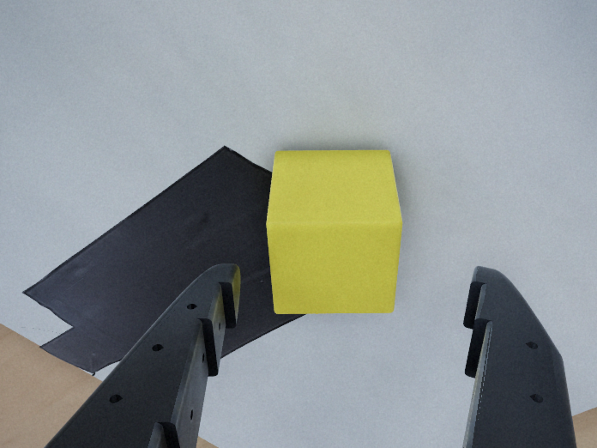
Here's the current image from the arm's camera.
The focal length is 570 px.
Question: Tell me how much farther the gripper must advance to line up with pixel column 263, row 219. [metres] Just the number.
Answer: 0.023

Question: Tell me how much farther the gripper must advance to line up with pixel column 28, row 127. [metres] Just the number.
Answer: 0.022

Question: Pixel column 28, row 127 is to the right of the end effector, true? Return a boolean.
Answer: False

